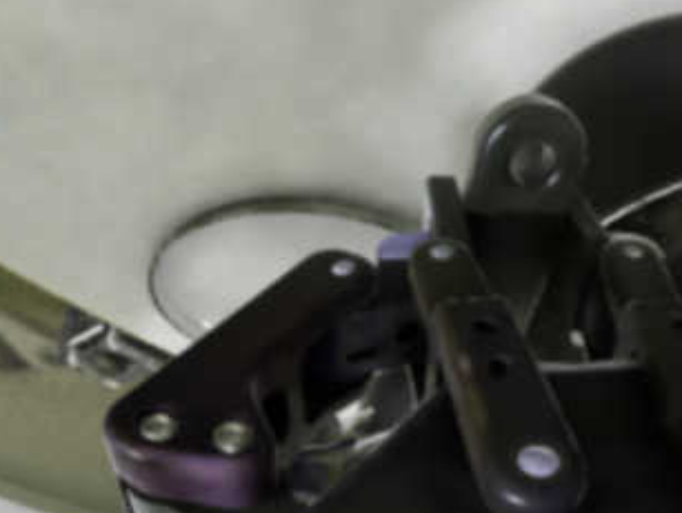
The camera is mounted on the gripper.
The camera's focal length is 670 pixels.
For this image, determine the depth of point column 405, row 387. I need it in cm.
Around 57.2 centimeters.
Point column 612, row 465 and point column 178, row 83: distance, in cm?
Around 30.7 centimeters.
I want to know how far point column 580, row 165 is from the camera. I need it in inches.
Around 5.2 inches.
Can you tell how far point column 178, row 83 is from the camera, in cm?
Around 33.5 centimeters.
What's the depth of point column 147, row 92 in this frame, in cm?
Around 34.1 centimeters.
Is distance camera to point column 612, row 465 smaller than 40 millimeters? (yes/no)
No.
